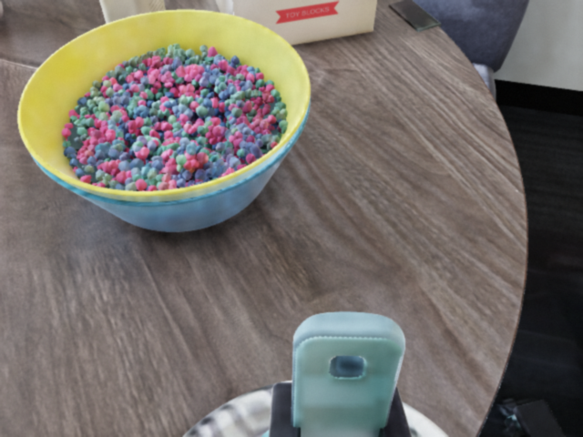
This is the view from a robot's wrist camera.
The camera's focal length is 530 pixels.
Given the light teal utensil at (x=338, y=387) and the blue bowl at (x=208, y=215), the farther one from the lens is the blue bowl.
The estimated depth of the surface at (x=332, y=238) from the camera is 35 centimetres.
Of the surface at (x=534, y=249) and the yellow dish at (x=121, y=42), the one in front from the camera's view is the yellow dish at (x=121, y=42).
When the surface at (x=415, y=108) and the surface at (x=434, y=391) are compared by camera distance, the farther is the surface at (x=415, y=108).
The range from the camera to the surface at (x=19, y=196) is 37 centimetres.
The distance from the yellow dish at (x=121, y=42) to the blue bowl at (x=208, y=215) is 15 centimetres.
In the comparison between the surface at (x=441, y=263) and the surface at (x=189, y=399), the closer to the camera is the surface at (x=189, y=399).
